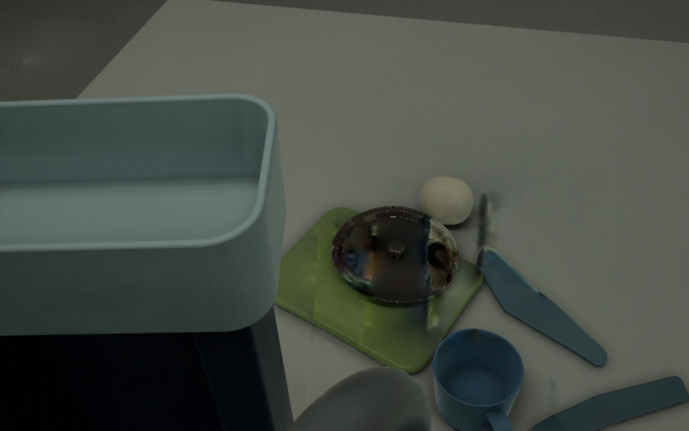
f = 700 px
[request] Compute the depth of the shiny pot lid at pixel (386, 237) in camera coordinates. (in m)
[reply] 0.547 m
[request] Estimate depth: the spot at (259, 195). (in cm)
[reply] 14.3 cm
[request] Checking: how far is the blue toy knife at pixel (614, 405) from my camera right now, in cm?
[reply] 44.5 cm
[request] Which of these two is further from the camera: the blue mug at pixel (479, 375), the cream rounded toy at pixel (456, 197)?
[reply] the cream rounded toy
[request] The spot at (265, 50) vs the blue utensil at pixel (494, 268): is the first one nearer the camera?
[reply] no
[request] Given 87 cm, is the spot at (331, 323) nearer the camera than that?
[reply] yes
